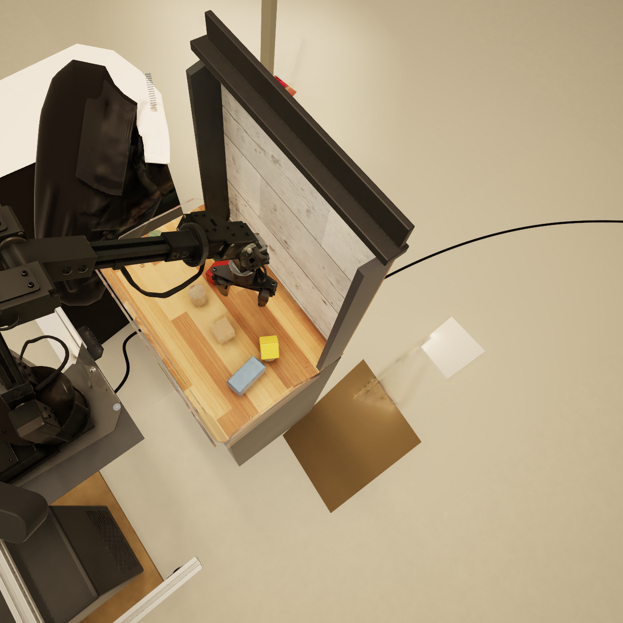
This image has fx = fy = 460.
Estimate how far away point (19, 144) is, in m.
0.942
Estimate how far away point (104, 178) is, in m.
0.884
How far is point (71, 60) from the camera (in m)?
1.039
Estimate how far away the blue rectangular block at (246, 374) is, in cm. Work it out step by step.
Actual span ≈ 6.3 cm
Endpoints: (232, 390), (260, 361)
Span in pixels = √((260 - 232)² + (390 - 361)²) = 40 px
Distance = focal length × actual span / span in pixels = 460 × 6.3 / 40 = 72.5 cm
